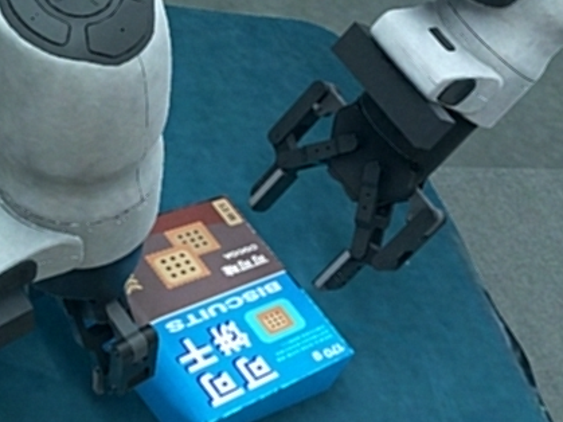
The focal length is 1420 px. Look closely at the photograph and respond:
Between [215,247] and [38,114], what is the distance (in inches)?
14.72

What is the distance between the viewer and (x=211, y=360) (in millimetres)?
935

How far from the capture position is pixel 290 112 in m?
1.026

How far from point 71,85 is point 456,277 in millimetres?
592

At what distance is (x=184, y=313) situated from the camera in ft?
3.127

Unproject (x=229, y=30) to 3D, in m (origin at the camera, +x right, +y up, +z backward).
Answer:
(-0.045, 0.158, -1.260)

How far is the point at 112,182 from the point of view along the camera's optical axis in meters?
0.700

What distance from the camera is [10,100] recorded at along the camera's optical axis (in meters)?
0.648

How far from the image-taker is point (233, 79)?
1.216 m

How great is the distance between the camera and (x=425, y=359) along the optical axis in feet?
3.547

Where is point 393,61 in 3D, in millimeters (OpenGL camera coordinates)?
(71, 96, -910)

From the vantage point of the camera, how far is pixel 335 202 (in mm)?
1163

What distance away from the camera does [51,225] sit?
0.719m

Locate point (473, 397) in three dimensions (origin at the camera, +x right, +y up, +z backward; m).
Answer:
(0.147, -0.142, -1.075)
